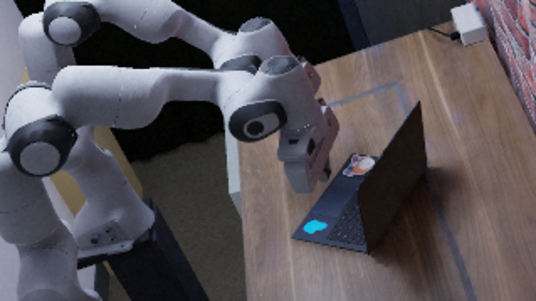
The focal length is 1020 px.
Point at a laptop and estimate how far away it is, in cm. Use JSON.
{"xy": [348, 214], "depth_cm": 238.8}
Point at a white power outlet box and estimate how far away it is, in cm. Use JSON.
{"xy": [469, 36], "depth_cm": 277.0}
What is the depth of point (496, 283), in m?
2.090
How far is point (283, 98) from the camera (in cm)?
191.2
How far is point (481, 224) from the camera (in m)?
2.237
